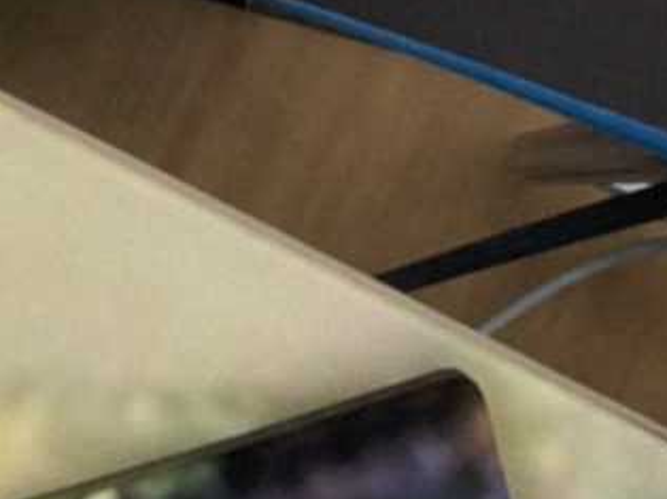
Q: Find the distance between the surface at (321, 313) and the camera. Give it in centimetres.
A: 10.7 cm
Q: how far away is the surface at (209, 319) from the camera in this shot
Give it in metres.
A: 0.106 m
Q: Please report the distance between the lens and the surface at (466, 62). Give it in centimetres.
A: 27.8 cm
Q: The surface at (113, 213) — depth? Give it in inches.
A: 4.1 in
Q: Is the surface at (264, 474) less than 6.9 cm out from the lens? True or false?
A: false
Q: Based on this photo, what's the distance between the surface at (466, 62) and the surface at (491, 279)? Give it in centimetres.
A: 58.7 cm
